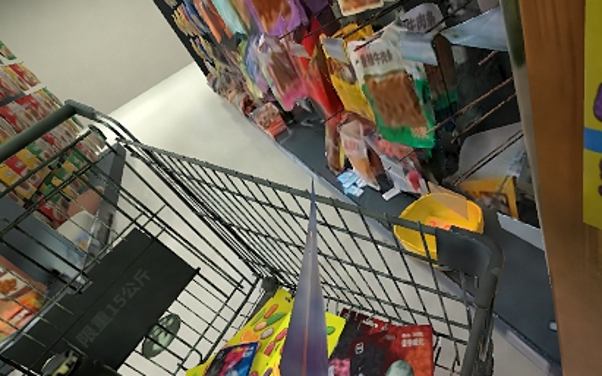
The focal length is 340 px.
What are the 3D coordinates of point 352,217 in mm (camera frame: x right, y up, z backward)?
(242, -128, -1462)

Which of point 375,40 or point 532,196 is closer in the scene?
point 375,40

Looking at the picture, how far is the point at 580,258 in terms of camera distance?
292 mm

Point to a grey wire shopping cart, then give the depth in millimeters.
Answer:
(155,272), 687 millimeters

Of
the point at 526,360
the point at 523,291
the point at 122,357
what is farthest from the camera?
the point at 526,360

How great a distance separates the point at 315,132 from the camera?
1858 mm

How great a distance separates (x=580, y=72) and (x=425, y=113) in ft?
1.685

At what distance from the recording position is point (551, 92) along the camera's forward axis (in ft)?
0.715

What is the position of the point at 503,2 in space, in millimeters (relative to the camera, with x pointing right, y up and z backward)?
(130, 118, -202)

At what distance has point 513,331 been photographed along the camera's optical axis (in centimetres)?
65.1

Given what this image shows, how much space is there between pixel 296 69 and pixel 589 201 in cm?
104.6

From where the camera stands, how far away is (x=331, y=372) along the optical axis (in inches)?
19.40

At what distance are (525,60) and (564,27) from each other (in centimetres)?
3.6

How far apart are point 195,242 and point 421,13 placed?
169.4 centimetres

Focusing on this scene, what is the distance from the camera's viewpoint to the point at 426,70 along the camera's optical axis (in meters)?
0.714

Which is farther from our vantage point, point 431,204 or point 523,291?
point 431,204

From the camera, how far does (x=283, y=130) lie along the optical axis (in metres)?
1.945

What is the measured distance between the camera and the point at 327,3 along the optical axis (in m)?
0.957
